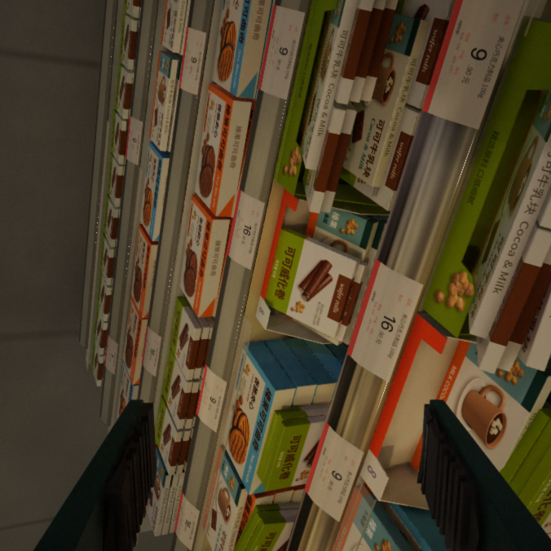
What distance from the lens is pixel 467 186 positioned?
0.41m

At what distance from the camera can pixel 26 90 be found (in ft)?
4.72

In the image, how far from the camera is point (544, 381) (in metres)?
0.42

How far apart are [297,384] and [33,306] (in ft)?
4.12

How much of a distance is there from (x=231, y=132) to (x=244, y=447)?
0.41m

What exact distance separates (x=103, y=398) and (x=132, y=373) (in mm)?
195

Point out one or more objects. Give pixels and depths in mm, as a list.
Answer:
- shelf price rail (362, 396): 497 mm
- green display tray (490, 176): 392 mm

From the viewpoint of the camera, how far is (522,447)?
1.451 ft

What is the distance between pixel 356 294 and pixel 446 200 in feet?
0.88

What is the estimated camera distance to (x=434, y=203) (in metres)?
0.42

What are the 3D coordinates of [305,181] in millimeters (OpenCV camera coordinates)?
(32, -101, 639)

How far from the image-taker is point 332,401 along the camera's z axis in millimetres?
525

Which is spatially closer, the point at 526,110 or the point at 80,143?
the point at 526,110

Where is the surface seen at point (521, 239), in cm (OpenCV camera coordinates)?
(14.6, -2.2, 35.7)

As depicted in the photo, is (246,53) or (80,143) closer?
(246,53)

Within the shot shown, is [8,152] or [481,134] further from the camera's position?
[8,152]

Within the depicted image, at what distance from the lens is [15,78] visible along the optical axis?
1414 mm

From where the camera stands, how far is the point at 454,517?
14.6 cm
